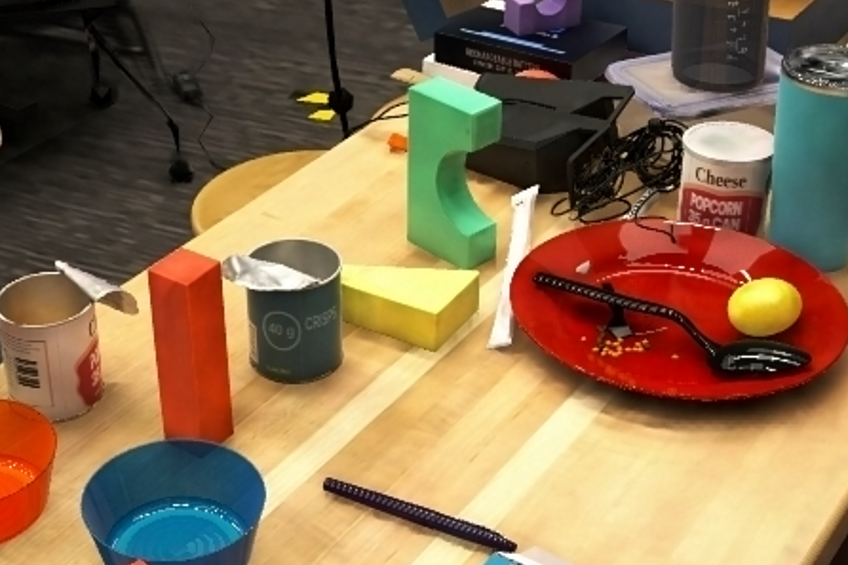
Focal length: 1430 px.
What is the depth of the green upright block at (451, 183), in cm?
125.4
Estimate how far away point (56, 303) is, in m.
1.111
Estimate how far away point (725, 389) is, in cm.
104.1
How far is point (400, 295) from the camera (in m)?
1.137
